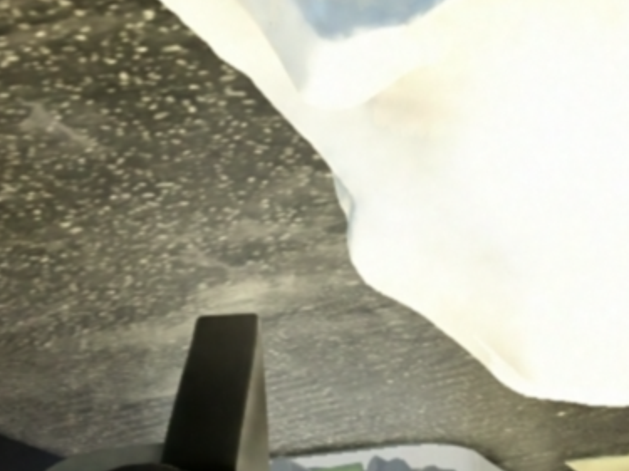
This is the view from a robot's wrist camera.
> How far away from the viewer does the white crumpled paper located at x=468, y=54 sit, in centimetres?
20.2 centimetres
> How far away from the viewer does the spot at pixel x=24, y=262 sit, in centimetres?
38.9 centimetres
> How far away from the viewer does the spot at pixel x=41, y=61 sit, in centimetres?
28.3 centimetres
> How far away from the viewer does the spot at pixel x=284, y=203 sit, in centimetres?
35.4 centimetres
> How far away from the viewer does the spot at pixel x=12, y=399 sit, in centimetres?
52.2 centimetres
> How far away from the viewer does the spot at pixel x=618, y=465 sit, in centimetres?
65.0 centimetres
